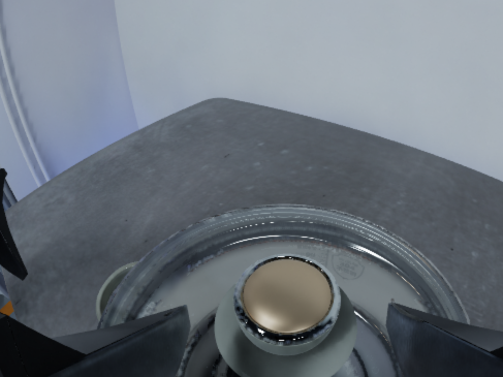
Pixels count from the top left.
**Question:** How big is the sideways gap from the hand to the surface at [476, 258], and which way?
**Answer:** right by 279mm

**Question:** For a straight-on approach to the surface at [240, 321], what lateral and vertical repositioning does the gripper need first?
**Answer:** left by 19mm and down by 4mm

**Question:** what is distance of the surface at [476, 258] to the camera
**Answer:** 357mm

